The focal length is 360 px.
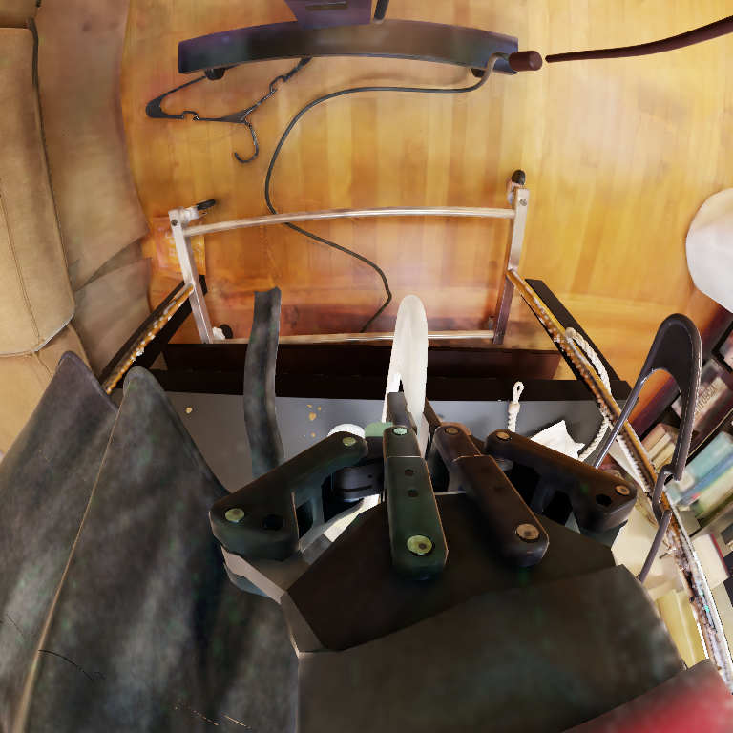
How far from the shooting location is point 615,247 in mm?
764

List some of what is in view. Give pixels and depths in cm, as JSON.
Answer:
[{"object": "clothes rack", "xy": [513, 240], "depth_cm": 65.9}, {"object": "white hanger", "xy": [415, 347], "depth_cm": 14.1}, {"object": "black hanger", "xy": [680, 345], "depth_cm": 17.1}]

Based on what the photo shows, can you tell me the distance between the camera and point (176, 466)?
17.7cm

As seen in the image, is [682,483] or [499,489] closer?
[499,489]

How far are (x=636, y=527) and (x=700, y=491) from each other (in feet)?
1.544

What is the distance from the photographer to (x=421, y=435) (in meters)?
0.145

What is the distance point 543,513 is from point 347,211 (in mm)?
644

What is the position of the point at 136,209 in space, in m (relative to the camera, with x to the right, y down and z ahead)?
(-0.548, -0.375, 0.683)

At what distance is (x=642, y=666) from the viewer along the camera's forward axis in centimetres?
2.3

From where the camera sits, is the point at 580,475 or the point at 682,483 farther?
the point at 682,483

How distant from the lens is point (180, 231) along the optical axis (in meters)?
0.649

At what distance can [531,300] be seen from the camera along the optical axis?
0.595 metres

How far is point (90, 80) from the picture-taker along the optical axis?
1.346 ft

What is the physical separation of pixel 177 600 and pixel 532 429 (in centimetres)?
51.3

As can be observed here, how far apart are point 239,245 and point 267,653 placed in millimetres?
832

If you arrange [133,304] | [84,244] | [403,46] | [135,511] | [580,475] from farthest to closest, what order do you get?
[133,304]
[84,244]
[403,46]
[135,511]
[580,475]

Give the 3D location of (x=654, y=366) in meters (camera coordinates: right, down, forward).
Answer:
(0.203, 0.000, 0.197)

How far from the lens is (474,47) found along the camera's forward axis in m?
0.423
